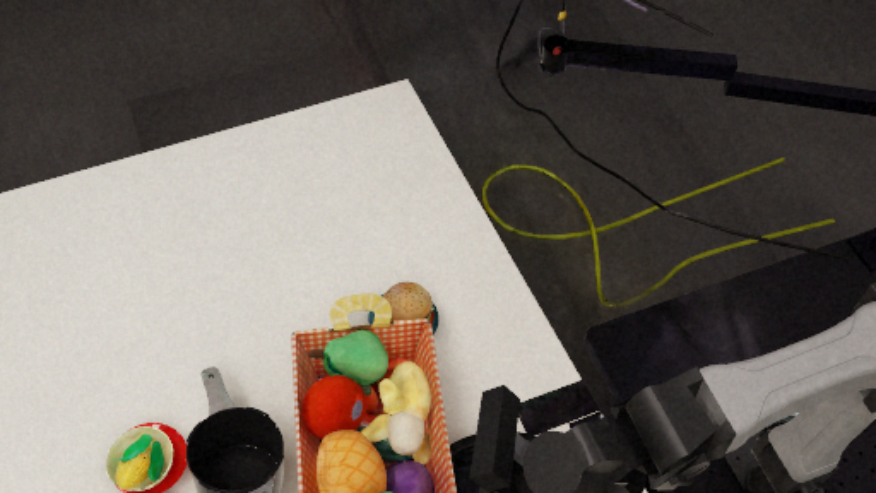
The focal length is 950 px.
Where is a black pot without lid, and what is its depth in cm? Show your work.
Pixel: (221, 447)
Opposite edges: (193, 429), (278, 429)
Size in pixels = 278 - 193 = 85 px
Physical size ≈ 10.1 cm
Distance = focal length * physical size / size in pixels = 950 * 10.1 / 85 = 112.9 cm
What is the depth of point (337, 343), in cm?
117.8
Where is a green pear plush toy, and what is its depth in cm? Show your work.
Pixel: (356, 355)
Opposite edges: (339, 337), (362, 384)
Size in pixels = sqrt((362 - 339)^2 + (384 - 337)^2) = 52 px
Physical size ≈ 7.0 cm
Distance = focal length * physical size / size in pixels = 950 * 7.0 / 52 = 127.9 cm
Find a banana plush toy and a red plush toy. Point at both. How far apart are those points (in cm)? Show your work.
Banana plush toy: at (416, 392), depth ≈ 115.9 cm
Red plush toy: at (341, 394), depth ≈ 114.6 cm
Offset in the image plane ≈ 9.1 cm
Depth offset = 115.9 - 114.6 = 1.3 cm
Distance = sqrt(offset in the image plane^2 + depth offset^2) = sqrt(9.1^2 + 1.3^2) = 9.2 cm
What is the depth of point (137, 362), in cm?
127.9
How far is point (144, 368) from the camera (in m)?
1.274
